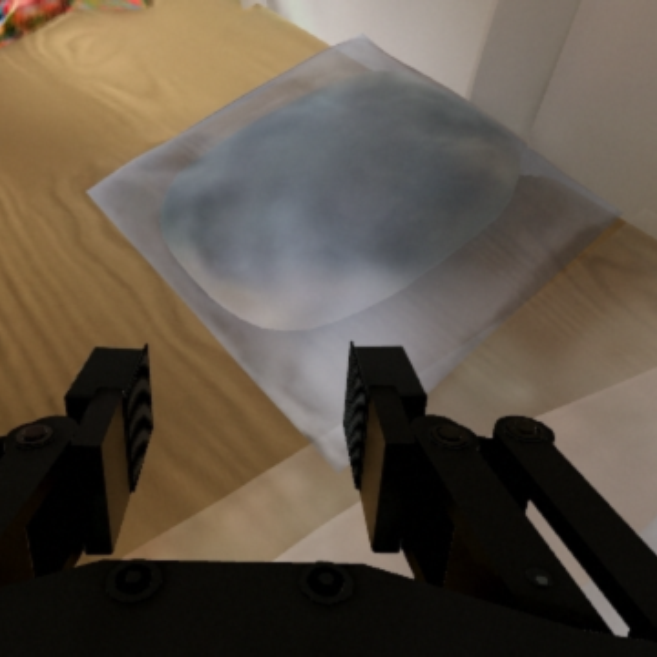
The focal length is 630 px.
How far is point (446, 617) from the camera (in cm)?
5.2
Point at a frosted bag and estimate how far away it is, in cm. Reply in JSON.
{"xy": [347, 245], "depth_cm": 31.1}
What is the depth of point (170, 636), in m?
0.049
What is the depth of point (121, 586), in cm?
5.3
